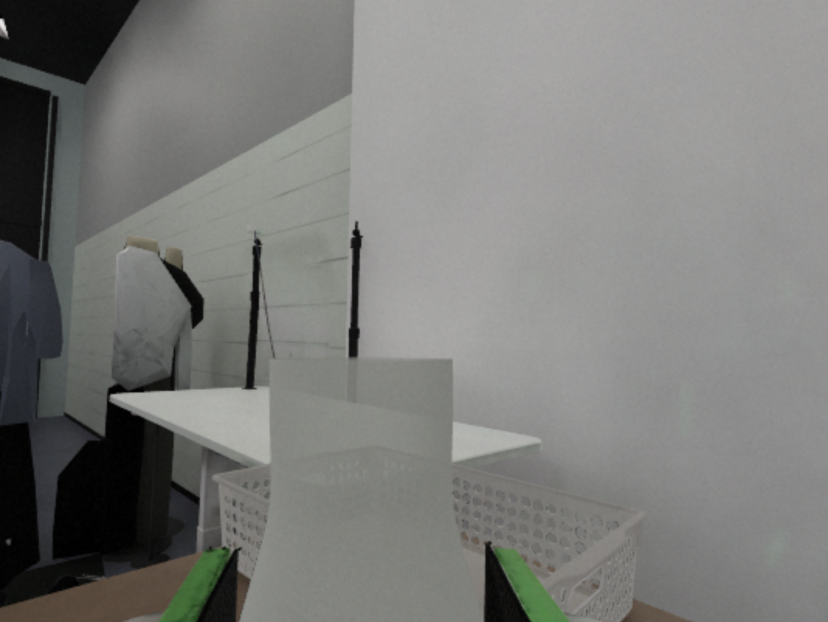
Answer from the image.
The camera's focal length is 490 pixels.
From the fingertips, the distance to the white plastic basket near (579, 599) comes to 33.9 cm.
